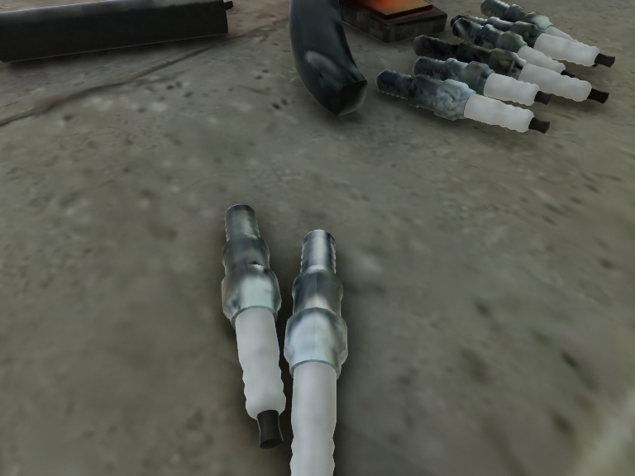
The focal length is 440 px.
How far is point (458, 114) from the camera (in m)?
0.203
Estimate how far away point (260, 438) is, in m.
0.100
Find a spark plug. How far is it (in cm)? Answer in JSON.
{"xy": [315, 328], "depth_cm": 11.4}
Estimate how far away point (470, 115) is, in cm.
20.1
